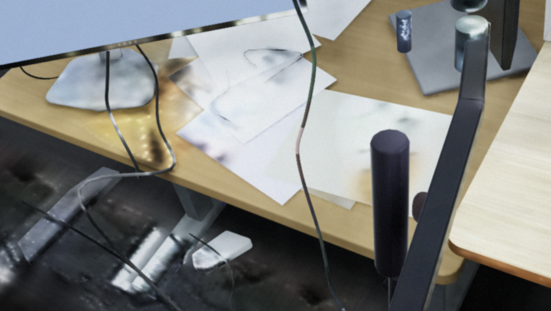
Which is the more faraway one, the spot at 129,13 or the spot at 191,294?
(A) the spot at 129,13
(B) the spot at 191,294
B
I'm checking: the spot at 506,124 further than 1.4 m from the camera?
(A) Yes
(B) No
B
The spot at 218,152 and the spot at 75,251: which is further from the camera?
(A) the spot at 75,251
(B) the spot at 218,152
A
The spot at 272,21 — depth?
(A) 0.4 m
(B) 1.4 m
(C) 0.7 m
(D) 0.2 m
B
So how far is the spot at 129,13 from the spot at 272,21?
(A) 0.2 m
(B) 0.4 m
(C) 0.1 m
B
